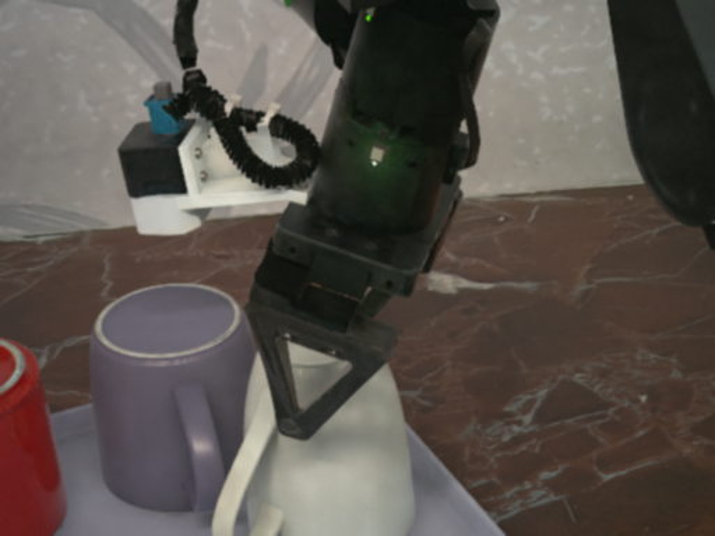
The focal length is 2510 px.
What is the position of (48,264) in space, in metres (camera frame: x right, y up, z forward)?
(-0.183, 0.002, 1.480)

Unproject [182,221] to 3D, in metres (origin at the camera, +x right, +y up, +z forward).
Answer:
(-0.079, 0.021, 1.134)

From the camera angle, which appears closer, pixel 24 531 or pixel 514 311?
pixel 24 531

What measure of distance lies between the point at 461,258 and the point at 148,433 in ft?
0.97

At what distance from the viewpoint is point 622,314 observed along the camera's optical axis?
1.38m

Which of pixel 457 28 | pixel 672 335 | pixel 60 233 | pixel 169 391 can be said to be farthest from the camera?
pixel 60 233

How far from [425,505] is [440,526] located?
2.0cm

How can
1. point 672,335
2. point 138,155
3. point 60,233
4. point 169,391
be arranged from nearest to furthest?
point 138,155, point 169,391, point 672,335, point 60,233

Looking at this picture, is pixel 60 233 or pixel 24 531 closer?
pixel 24 531

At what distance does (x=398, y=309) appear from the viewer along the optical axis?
140.7 centimetres

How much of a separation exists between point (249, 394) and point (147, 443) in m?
0.07

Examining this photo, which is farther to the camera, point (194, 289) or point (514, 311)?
point (514, 311)

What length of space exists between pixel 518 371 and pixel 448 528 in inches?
5.91

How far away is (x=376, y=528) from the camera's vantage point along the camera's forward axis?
3.906 ft

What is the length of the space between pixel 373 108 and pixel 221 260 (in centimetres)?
41.0

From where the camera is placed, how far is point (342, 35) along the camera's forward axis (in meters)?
1.12

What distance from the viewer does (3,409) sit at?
3.879 ft

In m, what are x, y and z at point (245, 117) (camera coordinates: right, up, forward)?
(-0.050, 0.067, 1.118)

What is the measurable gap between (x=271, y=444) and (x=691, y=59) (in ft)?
1.40

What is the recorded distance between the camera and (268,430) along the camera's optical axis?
116.2 centimetres

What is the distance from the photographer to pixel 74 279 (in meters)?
1.46

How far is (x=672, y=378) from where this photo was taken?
4.340ft

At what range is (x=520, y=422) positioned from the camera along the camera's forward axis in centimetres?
129.7
